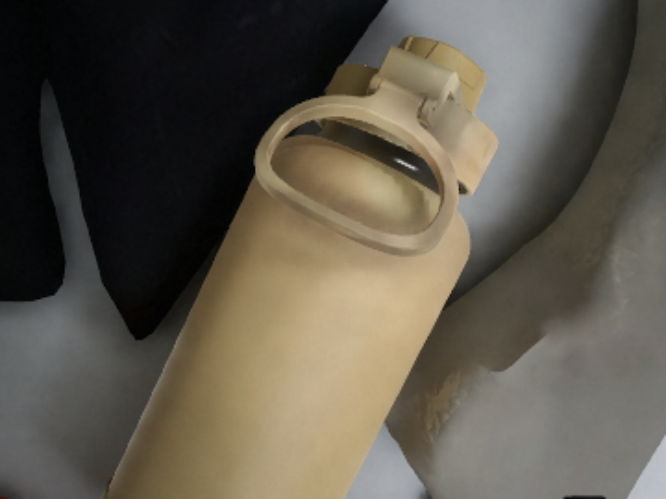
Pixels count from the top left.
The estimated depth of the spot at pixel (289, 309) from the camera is 8.0 inches.
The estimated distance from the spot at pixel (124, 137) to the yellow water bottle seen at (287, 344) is 3.9 inches.
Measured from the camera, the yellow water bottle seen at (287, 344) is 8.1 inches away.
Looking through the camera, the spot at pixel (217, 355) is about 8.4 inches away.
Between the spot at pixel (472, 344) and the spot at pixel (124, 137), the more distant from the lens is the spot at pixel (472, 344).
